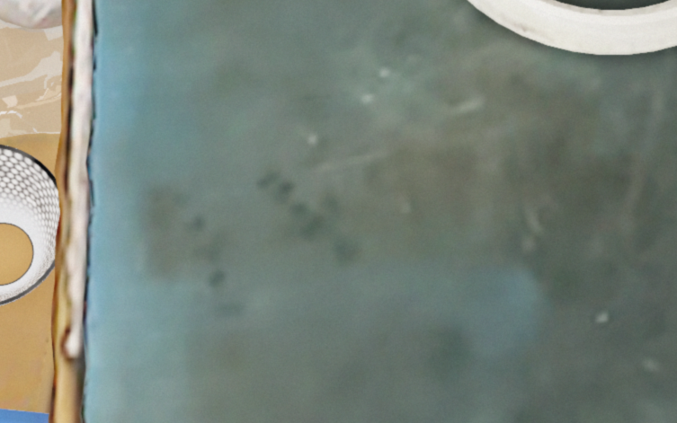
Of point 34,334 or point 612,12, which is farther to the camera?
point 34,334

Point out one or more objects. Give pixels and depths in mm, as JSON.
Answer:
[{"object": "white trim ring", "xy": [635, 29], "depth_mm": 443}]

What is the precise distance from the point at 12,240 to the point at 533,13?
540mm

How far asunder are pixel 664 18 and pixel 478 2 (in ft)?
0.13

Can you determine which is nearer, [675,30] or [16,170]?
[675,30]

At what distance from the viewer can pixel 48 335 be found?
3.056 ft

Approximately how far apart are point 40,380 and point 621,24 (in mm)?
535

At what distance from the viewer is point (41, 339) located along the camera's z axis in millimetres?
931

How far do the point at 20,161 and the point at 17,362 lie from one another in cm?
9.2

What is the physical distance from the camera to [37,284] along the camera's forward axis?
89.2 cm

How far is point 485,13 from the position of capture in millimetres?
451

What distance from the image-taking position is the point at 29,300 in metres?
0.94

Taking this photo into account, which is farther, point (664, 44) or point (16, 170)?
point (16, 170)

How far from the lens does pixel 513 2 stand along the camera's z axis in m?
0.45

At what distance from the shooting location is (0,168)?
92.3 cm

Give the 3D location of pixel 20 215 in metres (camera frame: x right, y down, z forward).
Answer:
(-0.146, 0.002, 0.943)

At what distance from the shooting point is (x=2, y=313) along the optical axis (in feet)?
3.07

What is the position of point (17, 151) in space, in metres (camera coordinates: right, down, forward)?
(-0.142, -0.027, 0.910)
